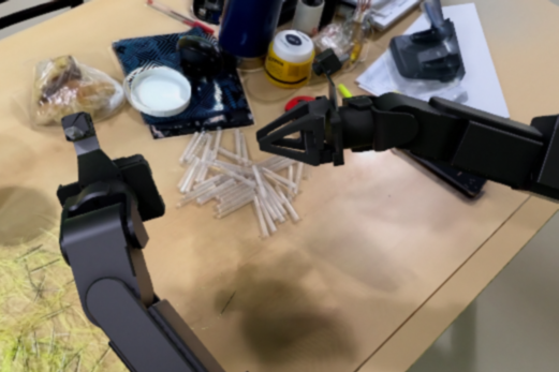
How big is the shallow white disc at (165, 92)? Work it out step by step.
Actual size ≈ 9.9 cm
Opposite edges: (131, 92), (190, 92)
Size in pixels = 190 − 131 = 59 px
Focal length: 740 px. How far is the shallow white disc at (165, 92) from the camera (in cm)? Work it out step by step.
Depth = focal length × actual size ÷ size in pixels = 740 × 9.9 ÷ 59 = 124.2 cm
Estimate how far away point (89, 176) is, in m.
0.774
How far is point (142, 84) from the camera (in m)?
1.241
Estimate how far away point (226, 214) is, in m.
1.095
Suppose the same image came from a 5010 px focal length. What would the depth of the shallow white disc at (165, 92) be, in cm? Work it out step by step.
Depth = focal length × actual size ÷ size in pixels = 5010 × 9.9 ÷ 59 = 840.7 cm
